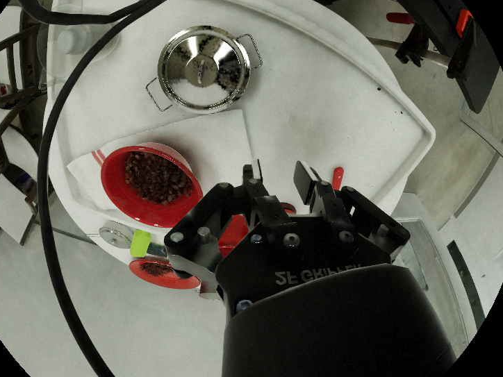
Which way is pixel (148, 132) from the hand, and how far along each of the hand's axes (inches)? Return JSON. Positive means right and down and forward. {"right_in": -6.5, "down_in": -0.3, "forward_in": 4.3}
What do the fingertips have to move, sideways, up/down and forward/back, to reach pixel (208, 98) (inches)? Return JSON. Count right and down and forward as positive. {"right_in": -2.6, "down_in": -2.1, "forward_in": 2.5}
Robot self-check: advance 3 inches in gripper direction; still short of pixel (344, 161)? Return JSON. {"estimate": true}
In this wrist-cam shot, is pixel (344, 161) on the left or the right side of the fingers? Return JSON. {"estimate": "right"}
